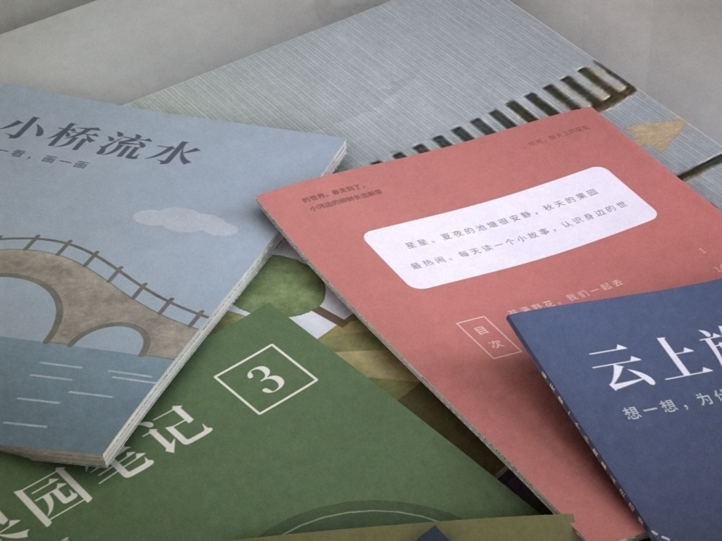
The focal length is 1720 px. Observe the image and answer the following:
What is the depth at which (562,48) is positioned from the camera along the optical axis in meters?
0.803

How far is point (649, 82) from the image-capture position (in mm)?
783

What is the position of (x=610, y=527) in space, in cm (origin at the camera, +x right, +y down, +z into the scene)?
(7.8, 8.0, 53.7)

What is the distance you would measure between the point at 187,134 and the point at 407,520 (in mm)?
252

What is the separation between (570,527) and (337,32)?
354mm

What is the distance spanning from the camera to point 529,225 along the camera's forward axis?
0.686m

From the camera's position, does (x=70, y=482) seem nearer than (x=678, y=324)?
Yes

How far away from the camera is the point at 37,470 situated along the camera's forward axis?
56.9cm

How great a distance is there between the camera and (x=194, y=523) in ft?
1.810

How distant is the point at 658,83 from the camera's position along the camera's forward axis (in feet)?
2.567

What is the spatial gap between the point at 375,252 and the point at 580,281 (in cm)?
7.9

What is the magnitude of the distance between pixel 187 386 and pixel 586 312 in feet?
0.469

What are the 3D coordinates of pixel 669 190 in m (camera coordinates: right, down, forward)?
(0.127, -0.033, 0.707)

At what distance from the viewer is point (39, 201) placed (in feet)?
2.298

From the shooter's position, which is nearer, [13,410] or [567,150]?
[13,410]

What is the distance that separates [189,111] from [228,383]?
206 mm

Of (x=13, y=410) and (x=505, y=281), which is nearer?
(x=13, y=410)

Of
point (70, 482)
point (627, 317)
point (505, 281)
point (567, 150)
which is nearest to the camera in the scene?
point (70, 482)

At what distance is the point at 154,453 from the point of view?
22.68 inches

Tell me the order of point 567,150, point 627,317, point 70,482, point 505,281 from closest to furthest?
point 70,482
point 627,317
point 505,281
point 567,150

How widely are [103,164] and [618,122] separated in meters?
0.225

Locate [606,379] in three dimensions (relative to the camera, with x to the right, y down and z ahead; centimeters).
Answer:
(8.3, 3.7, 58.2)

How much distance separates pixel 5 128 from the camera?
751mm
